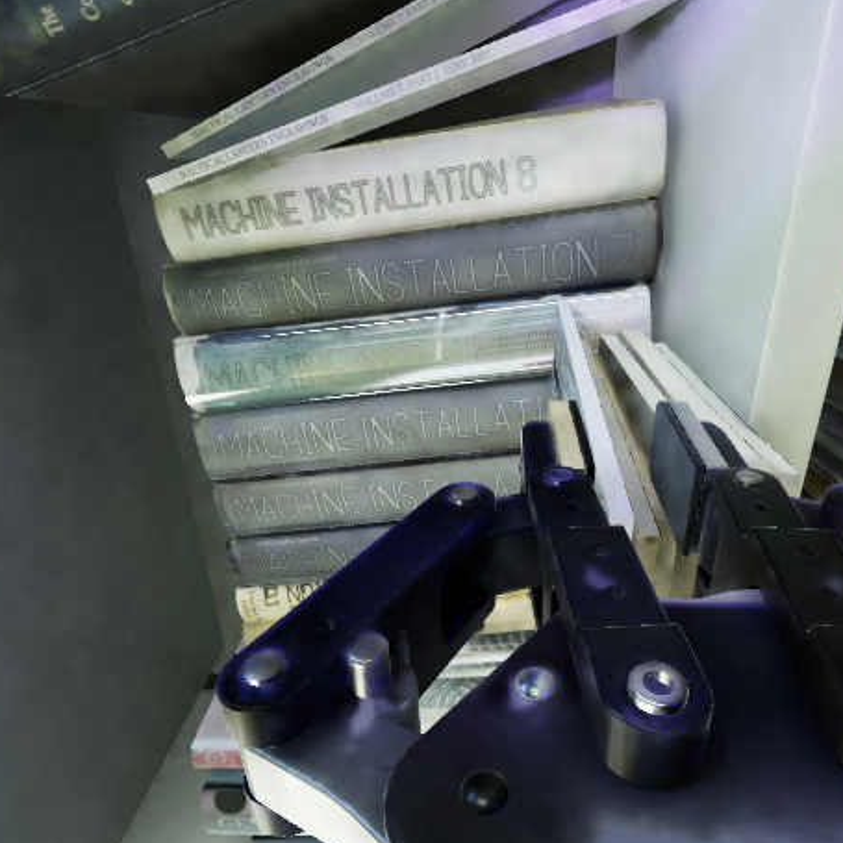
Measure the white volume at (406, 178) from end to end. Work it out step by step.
Actual size: about 25.1 cm
Edges: (156, 214), (666, 142)
Apparent size = sqrt((666 - 156)^2 + (214 - 142)^2) = 515 px
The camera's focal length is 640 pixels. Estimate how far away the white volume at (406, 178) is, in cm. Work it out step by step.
Distance from the camera = focal length * actual size / apparent size = 640 * 25.1 / 515 = 31.2 cm
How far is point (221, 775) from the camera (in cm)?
41.5
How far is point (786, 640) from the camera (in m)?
0.084
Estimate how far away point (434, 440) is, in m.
0.365
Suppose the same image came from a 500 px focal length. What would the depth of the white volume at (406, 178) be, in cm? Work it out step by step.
Distance from the camera = focal length * actual size / apparent size = 500 * 25.1 / 515 = 24.4 cm
